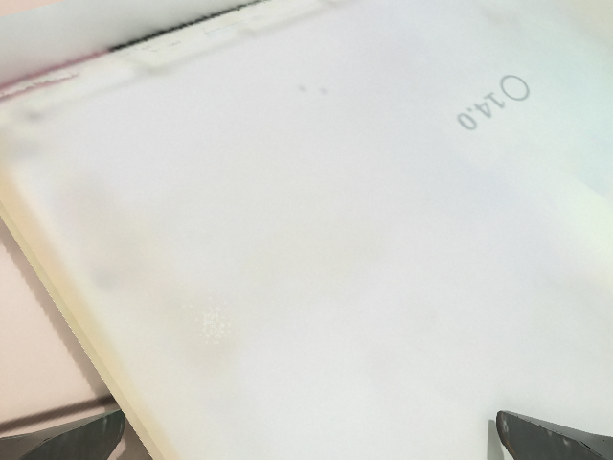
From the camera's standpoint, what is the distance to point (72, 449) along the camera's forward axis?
0.291 ft

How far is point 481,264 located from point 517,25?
150 millimetres

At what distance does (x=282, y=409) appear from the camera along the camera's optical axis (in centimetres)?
10.7

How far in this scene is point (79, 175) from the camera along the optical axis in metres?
0.125

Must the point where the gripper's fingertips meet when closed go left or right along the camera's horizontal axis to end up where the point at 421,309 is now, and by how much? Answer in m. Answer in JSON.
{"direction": "right", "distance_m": 0.035}

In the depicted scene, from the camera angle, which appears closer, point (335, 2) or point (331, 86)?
point (331, 86)

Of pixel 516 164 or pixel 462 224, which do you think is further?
pixel 516 164

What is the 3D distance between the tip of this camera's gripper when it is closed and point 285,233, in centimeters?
5.3

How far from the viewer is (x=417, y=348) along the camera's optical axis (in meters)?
0.122

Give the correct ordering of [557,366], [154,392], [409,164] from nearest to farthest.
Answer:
[154,392] → [557,366] → [409,164]

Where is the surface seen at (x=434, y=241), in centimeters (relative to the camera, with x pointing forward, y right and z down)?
(14.1, 4.3, 0.4)

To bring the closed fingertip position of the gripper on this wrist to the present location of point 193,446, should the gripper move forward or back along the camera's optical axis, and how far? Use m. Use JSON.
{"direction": "back", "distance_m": 0.027}

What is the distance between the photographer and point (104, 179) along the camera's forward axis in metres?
0.127

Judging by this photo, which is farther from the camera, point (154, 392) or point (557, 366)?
point (557, 366)

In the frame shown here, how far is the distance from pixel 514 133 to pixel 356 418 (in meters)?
0.135

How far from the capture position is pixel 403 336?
4.84 inches

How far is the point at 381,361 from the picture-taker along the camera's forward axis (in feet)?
0.387

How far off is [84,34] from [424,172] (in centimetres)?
13.5

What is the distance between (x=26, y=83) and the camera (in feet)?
0.449

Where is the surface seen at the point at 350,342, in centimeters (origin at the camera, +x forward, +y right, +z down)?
(11.9, 1.2, 3.2)

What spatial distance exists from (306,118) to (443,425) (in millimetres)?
110

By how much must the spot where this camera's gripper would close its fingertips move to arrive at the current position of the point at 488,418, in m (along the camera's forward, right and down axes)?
(-0.009, 0.050, 0.000)

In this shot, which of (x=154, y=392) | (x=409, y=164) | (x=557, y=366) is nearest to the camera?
(x=154, y=392)

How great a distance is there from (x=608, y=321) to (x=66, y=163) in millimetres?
183

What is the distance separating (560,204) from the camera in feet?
0.532

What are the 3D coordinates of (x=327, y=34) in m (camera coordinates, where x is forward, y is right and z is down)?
(0.182, 0.009, -0.085)

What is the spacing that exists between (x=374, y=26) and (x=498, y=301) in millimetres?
133
